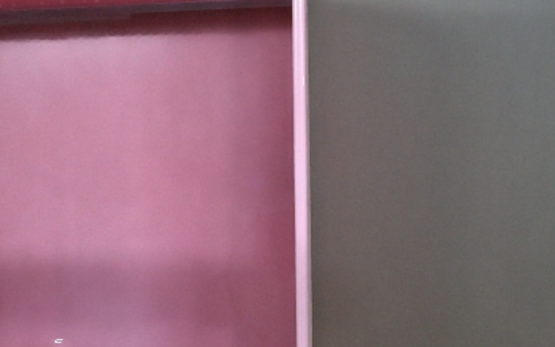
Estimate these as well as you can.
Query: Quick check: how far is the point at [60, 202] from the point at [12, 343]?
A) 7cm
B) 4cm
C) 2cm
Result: A)
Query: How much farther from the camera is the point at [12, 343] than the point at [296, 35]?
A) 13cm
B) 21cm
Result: A)
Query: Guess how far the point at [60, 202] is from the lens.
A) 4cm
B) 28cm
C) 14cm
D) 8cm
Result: B)
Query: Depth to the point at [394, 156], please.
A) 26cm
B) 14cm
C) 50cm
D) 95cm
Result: A)
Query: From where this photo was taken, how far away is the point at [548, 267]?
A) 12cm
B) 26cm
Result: B)
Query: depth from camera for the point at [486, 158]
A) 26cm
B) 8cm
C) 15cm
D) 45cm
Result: A)
